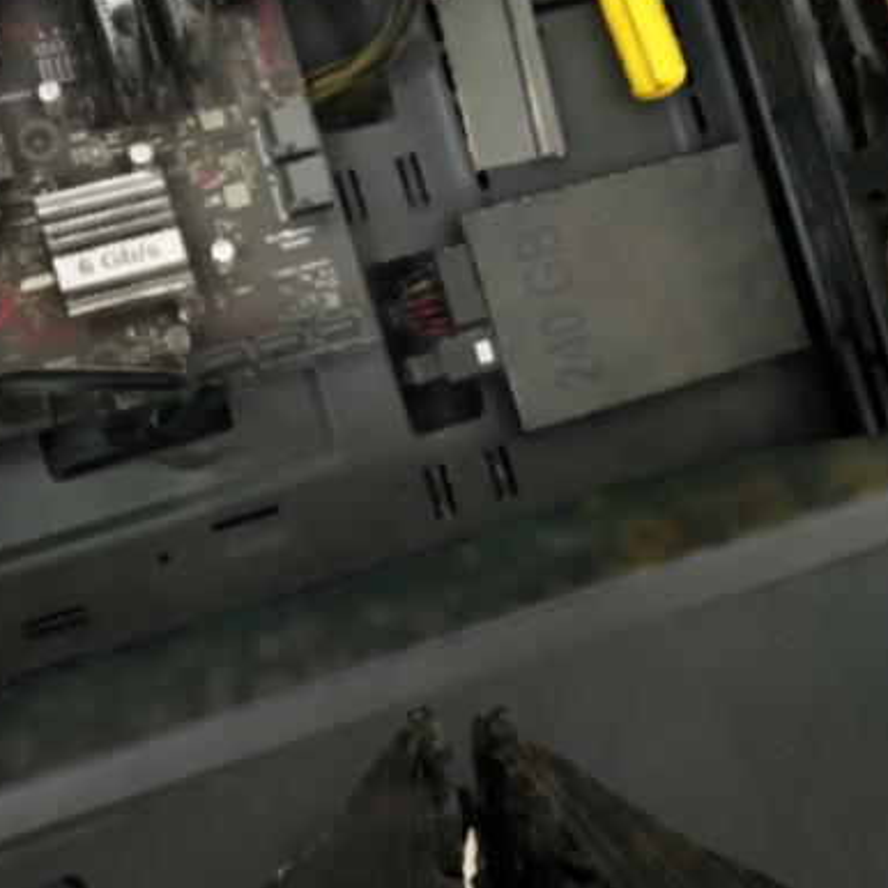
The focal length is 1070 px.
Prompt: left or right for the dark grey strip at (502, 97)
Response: right

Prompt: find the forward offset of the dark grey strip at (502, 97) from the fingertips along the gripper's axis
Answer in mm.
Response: 273

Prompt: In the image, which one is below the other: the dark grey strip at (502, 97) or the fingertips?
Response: the fingertips

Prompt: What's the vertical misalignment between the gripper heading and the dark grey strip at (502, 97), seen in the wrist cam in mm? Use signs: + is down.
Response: -59

